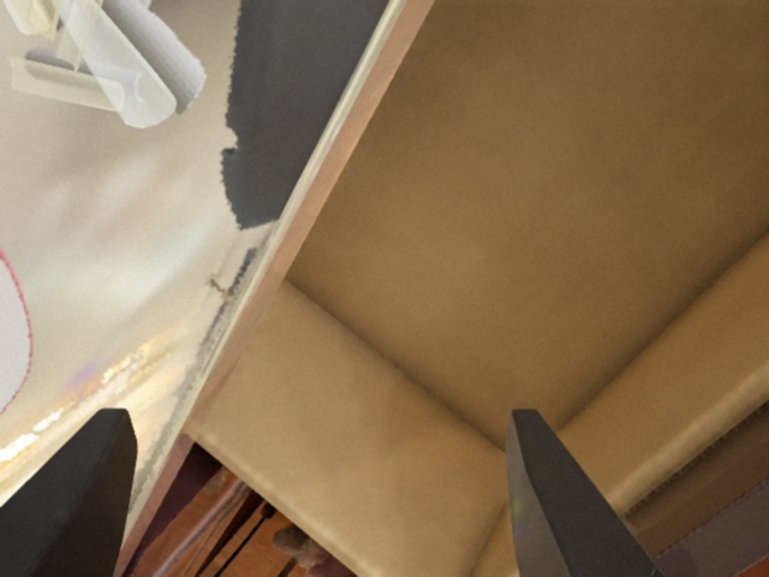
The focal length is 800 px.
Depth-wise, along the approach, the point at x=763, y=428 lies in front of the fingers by 7 centimeters.
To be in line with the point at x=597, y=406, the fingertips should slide 11 centimeters to the right.
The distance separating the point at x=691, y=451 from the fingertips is 17 centimeters.
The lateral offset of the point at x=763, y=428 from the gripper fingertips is 12 centimeters to the right.
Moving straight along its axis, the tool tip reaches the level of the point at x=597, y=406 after 18 centimeters.
